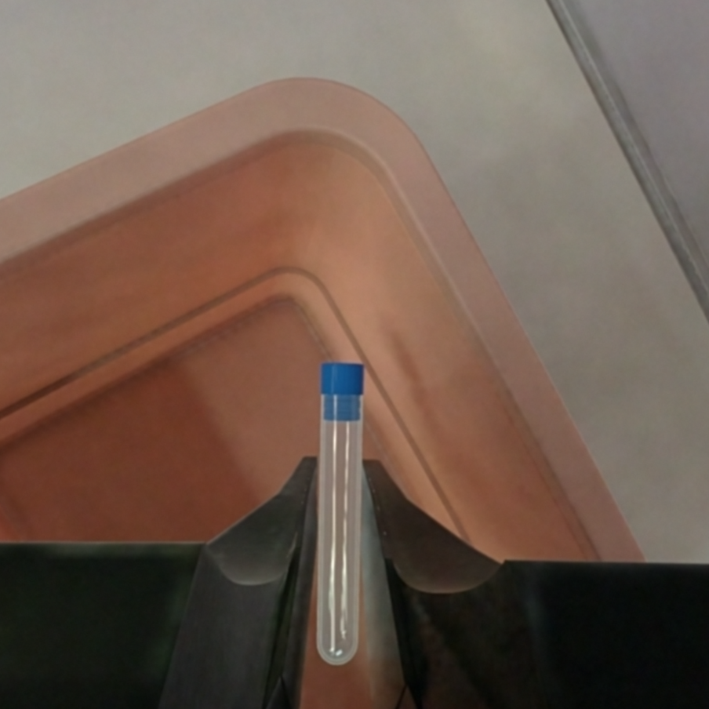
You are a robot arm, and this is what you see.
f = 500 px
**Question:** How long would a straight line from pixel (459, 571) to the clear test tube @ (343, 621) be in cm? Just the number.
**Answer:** 8.2

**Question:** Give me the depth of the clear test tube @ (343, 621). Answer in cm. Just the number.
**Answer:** 13.4

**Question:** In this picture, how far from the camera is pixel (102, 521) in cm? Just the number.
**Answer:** 23.1

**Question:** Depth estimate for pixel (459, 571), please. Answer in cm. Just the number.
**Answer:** 6.7

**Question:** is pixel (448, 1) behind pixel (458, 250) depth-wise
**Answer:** yes

